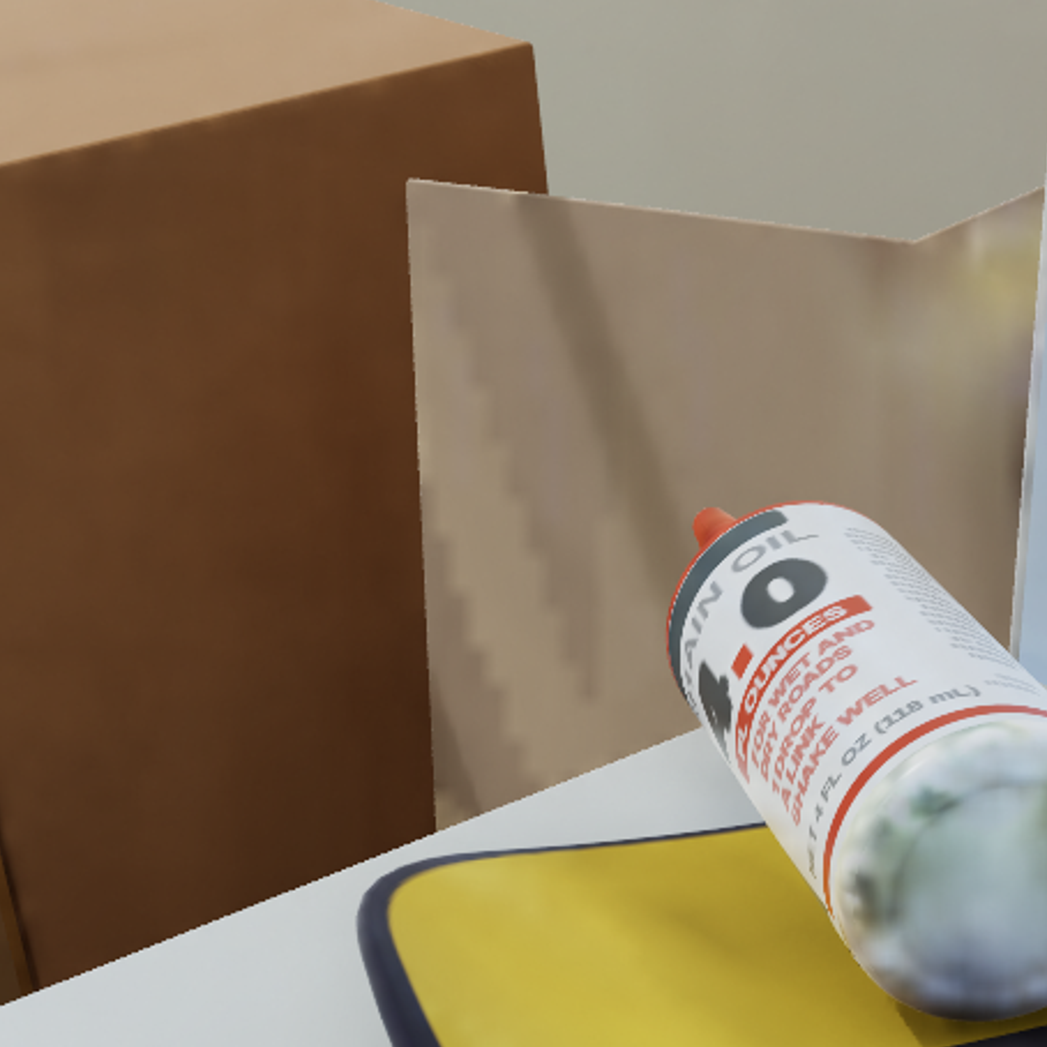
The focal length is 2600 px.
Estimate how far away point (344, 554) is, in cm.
117.3
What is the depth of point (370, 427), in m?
1.153
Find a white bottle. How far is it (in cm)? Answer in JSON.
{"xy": [840, 656], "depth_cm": 34.9}
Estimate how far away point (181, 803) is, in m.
1.176
